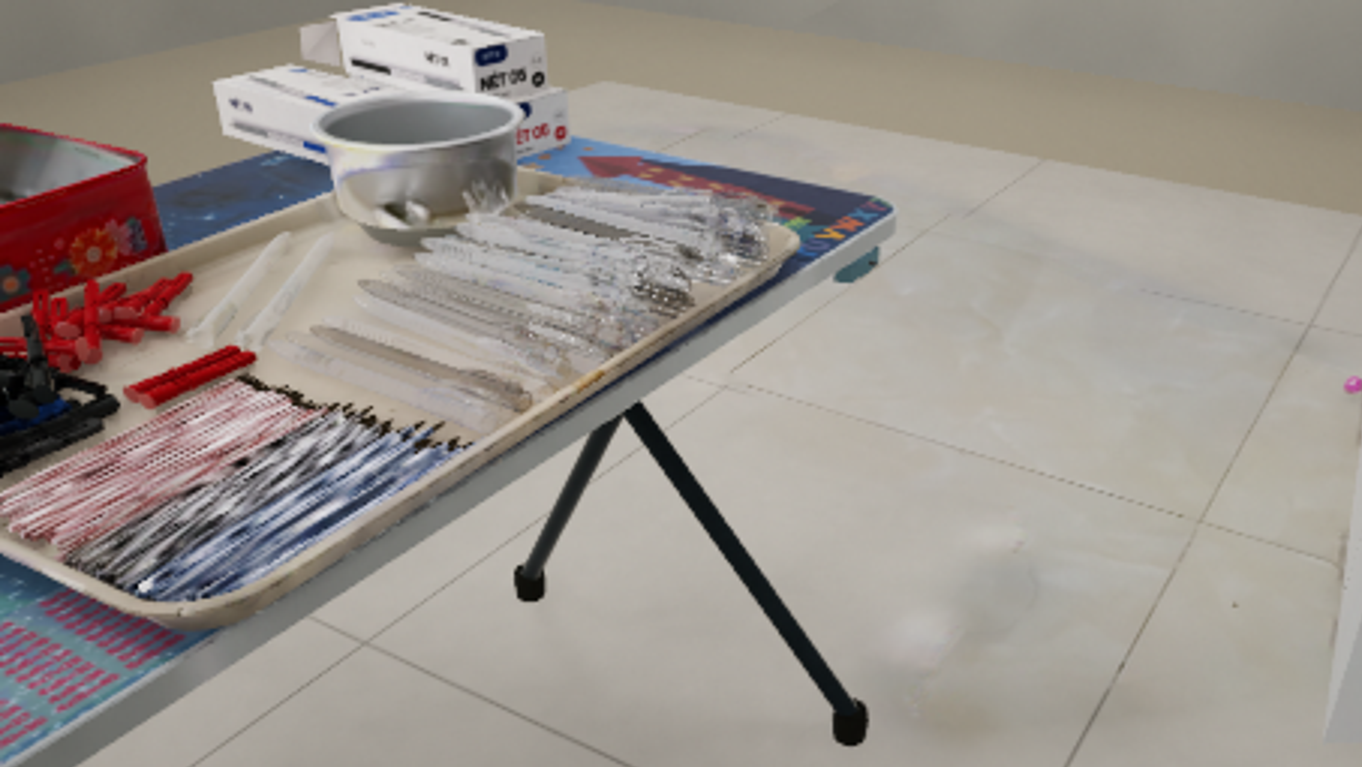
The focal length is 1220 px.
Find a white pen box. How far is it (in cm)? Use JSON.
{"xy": [377, 31], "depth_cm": 84.1}
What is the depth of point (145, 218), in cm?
63.0
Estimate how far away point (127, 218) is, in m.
0.62
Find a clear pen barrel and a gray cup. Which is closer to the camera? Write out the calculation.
Clear pen barrel: at (524, 341), depth ≈ 53.5 cm
Gray cup: at (386, 187), depth ≈ 64.6 cm
Depths: 53.5 < 64.6
Closer: clear pen barrel
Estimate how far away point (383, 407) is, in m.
0.52
